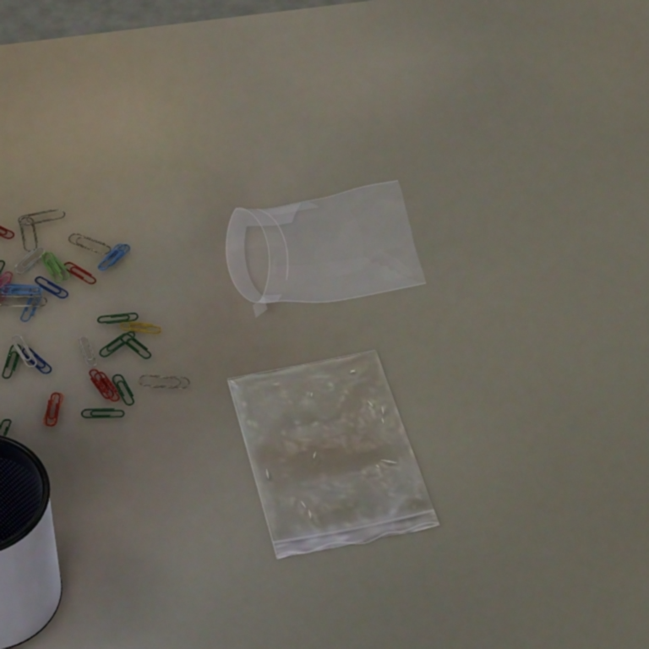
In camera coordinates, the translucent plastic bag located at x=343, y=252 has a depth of 1.4 m.
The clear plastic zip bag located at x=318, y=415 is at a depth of 1.4 m.
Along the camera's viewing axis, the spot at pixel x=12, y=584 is 1.2 m out.
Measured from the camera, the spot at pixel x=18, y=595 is 1.2 m away.
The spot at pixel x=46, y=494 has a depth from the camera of 1.2 m.
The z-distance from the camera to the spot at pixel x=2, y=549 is 1.2 m.
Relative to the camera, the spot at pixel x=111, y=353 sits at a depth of 1.4 m.
